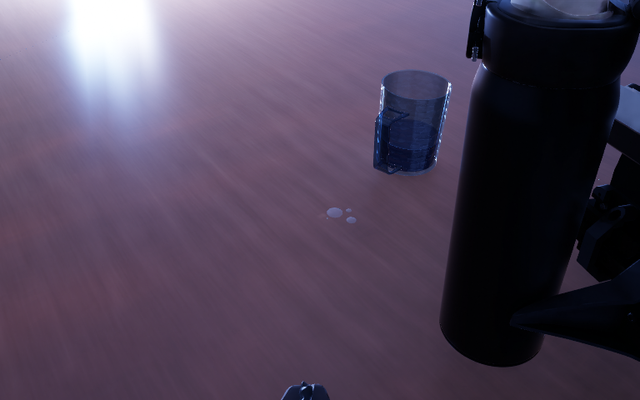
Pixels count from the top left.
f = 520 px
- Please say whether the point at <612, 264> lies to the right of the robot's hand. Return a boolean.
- True
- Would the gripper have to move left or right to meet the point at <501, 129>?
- Right
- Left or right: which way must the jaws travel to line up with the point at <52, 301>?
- Left
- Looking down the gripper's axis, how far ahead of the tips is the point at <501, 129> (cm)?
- ~15.4cm
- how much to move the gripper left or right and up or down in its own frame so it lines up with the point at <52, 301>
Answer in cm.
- 22.6cm left, 18.2cm down
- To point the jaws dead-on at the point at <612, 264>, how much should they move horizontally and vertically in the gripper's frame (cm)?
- 17.9cm right, 8.7cm down
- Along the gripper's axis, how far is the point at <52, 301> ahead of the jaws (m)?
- ~0.287m
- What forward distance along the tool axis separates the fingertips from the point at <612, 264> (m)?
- ~0.197m
